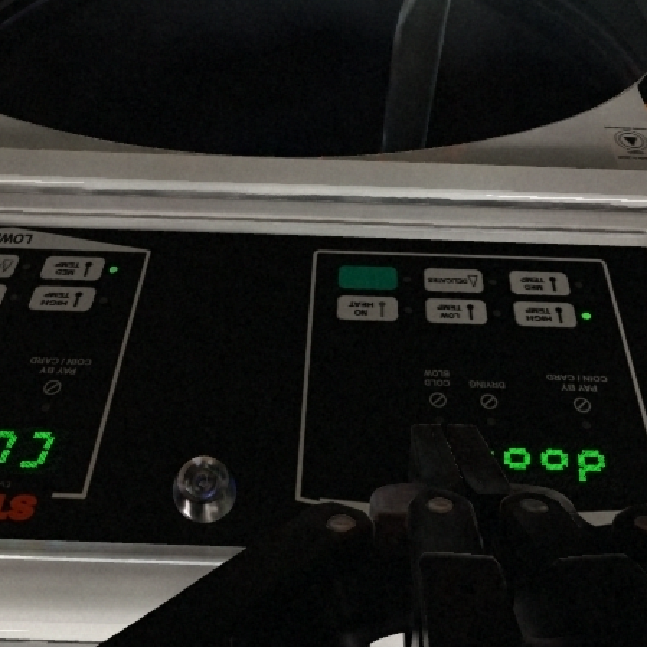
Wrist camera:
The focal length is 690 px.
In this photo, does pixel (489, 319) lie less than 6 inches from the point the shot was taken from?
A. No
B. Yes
A.
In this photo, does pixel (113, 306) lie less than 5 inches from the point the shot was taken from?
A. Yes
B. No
B.
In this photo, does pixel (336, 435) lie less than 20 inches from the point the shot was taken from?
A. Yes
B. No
A.
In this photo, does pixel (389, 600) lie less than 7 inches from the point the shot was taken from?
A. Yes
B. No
A.
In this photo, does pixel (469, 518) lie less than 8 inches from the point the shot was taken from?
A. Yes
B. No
A.
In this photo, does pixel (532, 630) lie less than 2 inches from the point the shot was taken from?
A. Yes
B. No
B.
